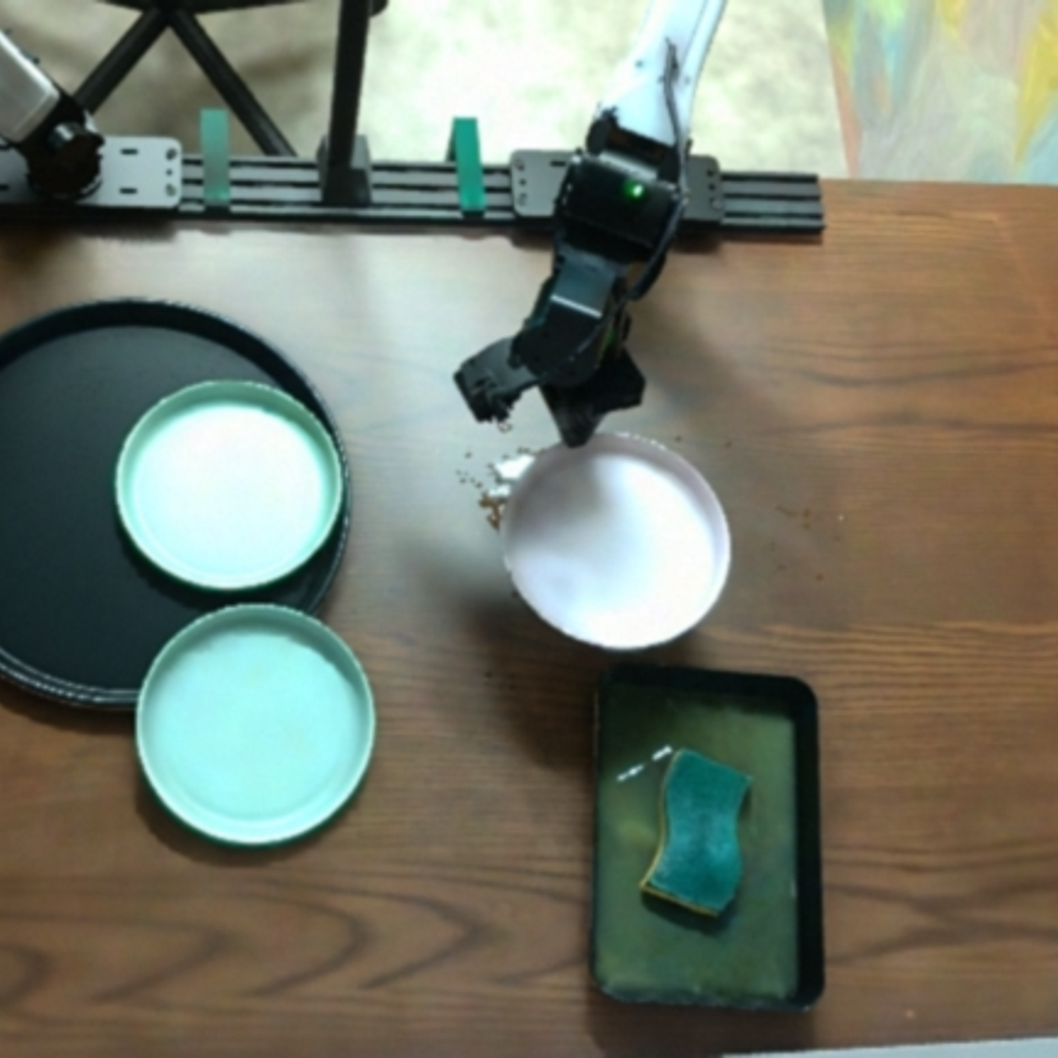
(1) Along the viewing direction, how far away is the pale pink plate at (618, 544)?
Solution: 1.24 m.
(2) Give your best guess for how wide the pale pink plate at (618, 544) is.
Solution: 0.18 m.
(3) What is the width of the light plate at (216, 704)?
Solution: 0.18 m.
